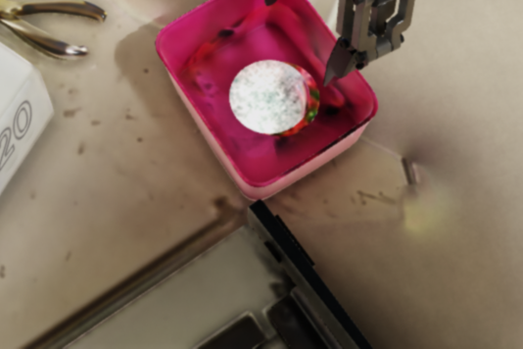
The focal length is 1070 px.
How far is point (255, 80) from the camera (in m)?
0.712
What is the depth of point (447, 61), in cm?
74.1
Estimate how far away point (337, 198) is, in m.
0.704
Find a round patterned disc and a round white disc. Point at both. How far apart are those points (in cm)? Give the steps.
Round patterned disc: at (313, 110), depth ≈ 70.5 cm
Round white disc: at (259, 93), depth ≈ 70.7 cm
Offset across the image ≈ 3.8 cm
Depth offset = 70.7 - 70.5 = 0.2 cm
Distance = sqrt(offset across the image^2 + depth offset^2) = sqrt(3.8^2 + 0.2^2) = 3.8 cm
